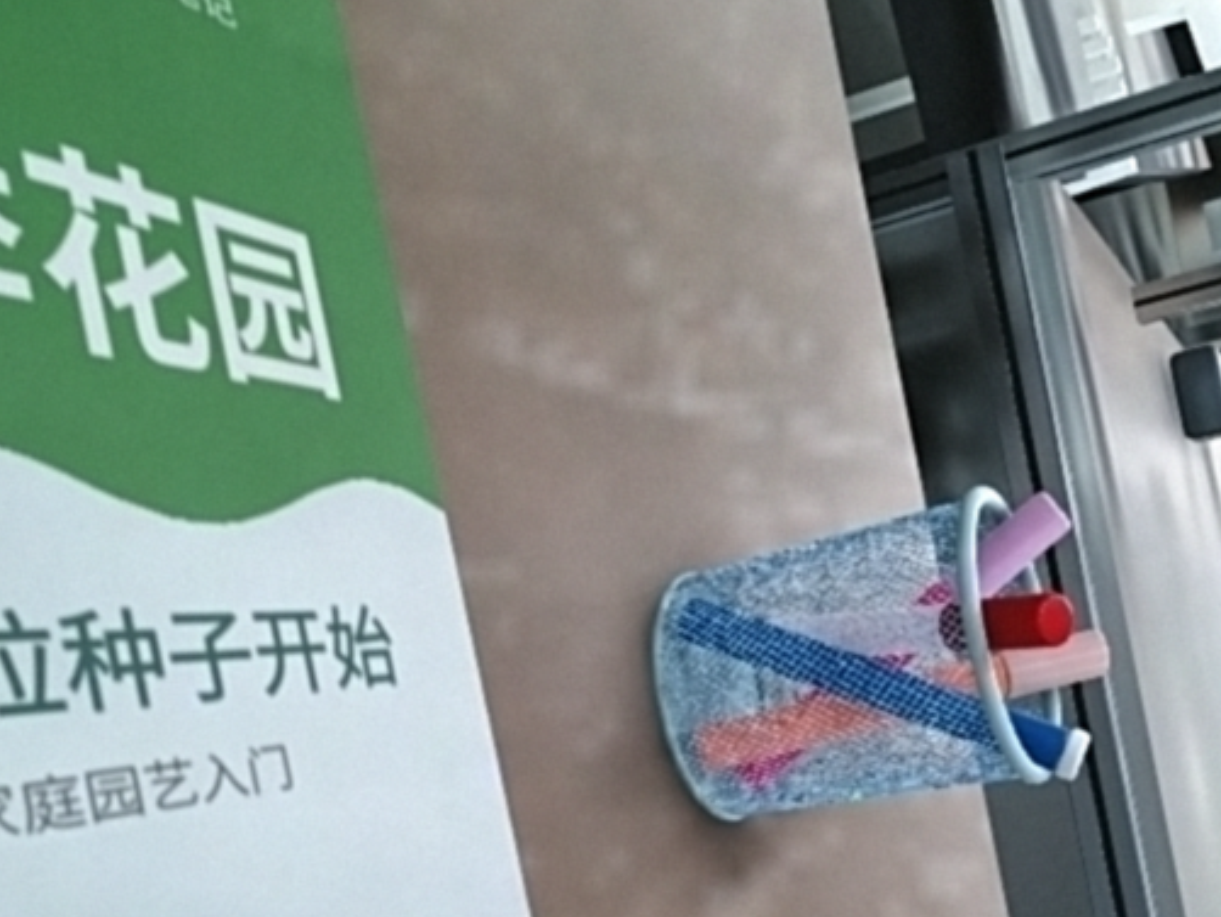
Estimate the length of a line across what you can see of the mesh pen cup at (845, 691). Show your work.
Actual size ≈ 7.9 cm
Edge pixels: (822, 538), (861, 797)
Apparent size = √((861 - 822)² + (797 - 538)²) = 262 px
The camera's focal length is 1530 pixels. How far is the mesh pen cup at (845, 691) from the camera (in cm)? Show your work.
Depth = focal length × actual size / apparent size = 1530 × 7.9 / 262 = 46.1 cm
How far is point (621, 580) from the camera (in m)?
0.455
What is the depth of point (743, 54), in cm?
65.3
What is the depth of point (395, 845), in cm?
24.9
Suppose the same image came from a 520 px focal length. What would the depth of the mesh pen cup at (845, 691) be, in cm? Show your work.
Depth = focal length × actual size / apparent size = 520 × 7.9 / 262 = 15.7 cm
